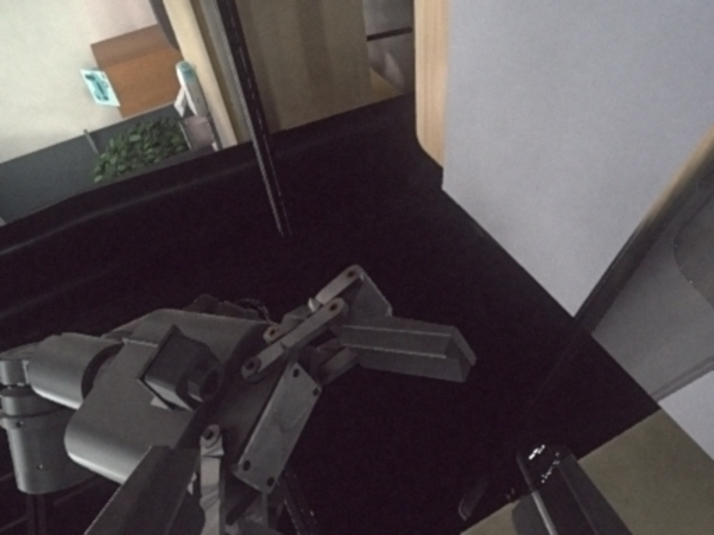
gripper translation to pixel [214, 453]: 60mm left, then 47mm down, then 66mm forward.
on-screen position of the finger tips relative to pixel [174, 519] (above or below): Above.
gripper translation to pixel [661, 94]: 200mm right, then 101mm up, then 246mm forward.
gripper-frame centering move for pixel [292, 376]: 29mm left, then 24mm down.
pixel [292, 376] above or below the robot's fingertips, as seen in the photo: Above.
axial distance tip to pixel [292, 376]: 89mm.
